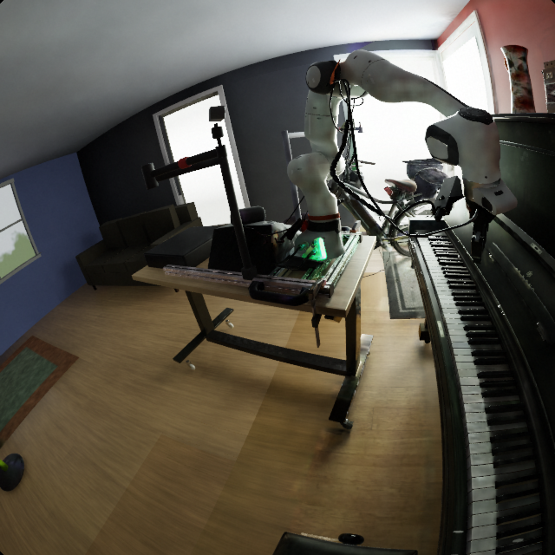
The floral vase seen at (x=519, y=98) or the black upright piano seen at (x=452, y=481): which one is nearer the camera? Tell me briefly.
The black upright piano is closest.

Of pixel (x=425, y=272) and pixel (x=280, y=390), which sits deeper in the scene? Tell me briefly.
Pixel (x=280, y=390), I'd say.

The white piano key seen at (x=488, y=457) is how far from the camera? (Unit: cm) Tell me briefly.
Its depth is about 29.8 centimetres.

